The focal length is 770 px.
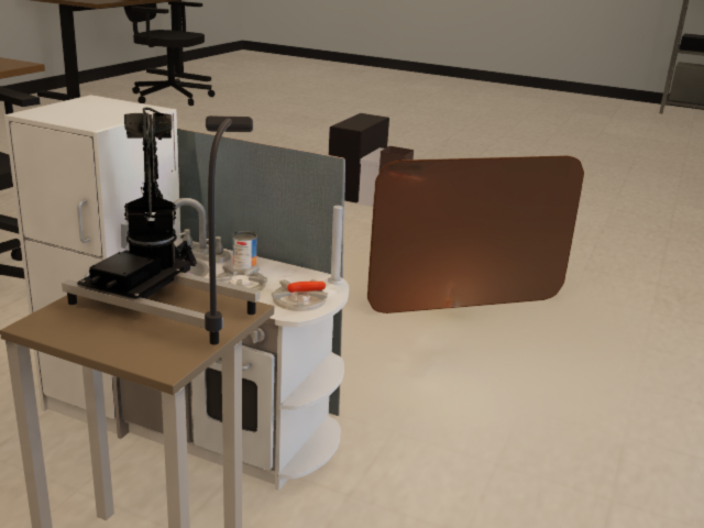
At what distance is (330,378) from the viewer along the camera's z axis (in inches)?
79.36

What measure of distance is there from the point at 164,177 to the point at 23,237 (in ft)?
1.31

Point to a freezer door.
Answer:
(48, 205)

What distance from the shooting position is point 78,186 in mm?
1899

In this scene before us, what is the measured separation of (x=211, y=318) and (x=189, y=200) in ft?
2.27

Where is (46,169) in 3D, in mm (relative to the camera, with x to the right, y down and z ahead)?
(-758, -234, 1925)

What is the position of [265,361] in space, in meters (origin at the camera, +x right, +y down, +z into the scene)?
(-0.207, 0.233, 1.855)

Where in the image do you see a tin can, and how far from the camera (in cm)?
(244,261), 204.8 cm

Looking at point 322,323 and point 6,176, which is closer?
point 322,323

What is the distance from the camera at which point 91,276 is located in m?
1.54

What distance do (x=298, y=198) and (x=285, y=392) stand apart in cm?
51.6

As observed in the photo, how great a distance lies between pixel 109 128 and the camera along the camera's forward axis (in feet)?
6.10

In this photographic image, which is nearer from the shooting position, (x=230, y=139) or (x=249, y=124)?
(x=249, y=124)

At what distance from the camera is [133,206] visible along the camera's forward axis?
1.61 metres

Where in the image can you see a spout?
(200, 208)

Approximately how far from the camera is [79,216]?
1893 millimetres

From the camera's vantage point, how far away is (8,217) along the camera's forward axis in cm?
355.5

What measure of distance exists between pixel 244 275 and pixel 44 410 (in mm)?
778

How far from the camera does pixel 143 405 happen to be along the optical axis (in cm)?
208.9

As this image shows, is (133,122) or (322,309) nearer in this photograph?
(133,122)
